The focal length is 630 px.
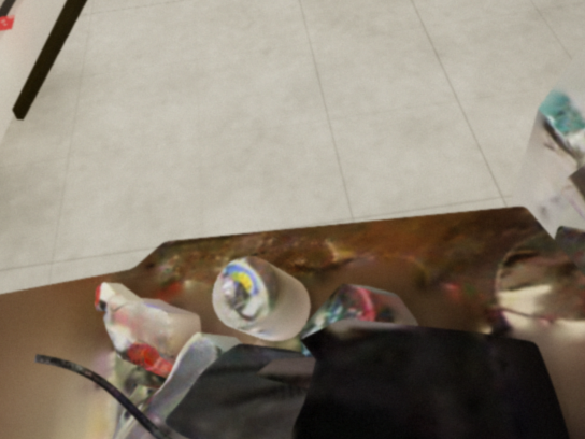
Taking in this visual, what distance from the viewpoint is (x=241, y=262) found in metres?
0.535

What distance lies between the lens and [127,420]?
49.7 cm

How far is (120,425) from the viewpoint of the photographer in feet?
1.627

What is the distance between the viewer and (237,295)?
1.725 feet

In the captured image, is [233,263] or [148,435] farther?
[233,263]

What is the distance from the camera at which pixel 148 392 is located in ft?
1.685

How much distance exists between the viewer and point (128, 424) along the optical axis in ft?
1.614

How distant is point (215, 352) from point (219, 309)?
37 millimetres

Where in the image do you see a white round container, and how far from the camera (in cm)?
(269, 314), 51.1 cm

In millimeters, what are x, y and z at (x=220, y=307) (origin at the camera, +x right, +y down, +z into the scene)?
(-60, 74, 529)

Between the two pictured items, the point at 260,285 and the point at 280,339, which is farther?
the point at 280,339

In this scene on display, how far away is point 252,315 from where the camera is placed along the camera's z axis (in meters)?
0.513

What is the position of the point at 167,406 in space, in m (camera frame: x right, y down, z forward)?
(-0.096, 0.144, 0.483)

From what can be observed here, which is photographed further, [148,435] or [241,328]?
[241,328]

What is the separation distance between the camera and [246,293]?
1.713 ft

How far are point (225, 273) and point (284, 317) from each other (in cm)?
6.3

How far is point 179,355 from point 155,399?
1.62 inches

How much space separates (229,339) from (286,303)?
0.059 meters
